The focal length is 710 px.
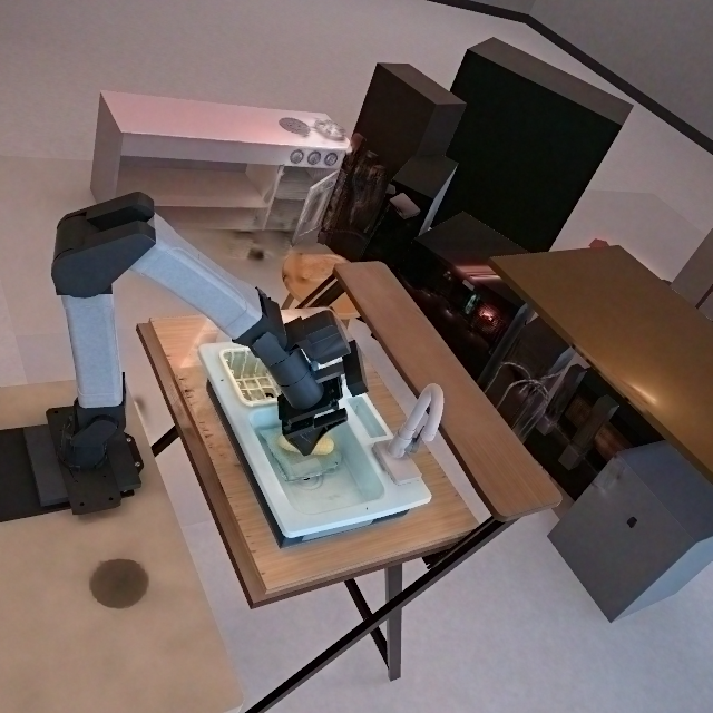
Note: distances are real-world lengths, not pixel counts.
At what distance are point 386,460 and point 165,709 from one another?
0.47 metres

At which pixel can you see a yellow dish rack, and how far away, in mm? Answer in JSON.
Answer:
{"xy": [236, 384], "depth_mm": 1155}

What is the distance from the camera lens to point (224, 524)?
1.07 meters

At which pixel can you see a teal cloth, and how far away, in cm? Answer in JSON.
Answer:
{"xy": [293, 462], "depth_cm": 114.6}

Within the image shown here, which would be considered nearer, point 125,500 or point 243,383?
point 125,500

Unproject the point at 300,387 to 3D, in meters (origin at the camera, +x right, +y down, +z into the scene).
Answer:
(-0.082, 0.044, 1.036)

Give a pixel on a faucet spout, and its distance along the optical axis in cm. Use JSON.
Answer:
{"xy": [406, 437], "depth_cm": 112.1}

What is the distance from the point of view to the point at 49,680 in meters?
0.85

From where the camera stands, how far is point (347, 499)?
1138mm

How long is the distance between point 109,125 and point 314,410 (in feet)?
6.60

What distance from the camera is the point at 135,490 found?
108.3 centimetres

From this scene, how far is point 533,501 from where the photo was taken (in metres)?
1.17

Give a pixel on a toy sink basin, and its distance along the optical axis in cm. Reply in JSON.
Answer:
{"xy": [304, 520], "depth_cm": 100.7}

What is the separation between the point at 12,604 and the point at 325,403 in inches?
19.05

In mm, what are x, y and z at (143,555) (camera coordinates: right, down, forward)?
(-301, 280, 1008)

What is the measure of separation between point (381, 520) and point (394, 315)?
46.1 centimetres

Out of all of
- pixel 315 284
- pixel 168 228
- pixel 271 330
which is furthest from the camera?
pixel 315 284

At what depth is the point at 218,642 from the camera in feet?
3.12

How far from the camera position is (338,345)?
1.00 meters

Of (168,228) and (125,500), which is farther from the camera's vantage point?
(125,500)

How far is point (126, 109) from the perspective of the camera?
2.65m
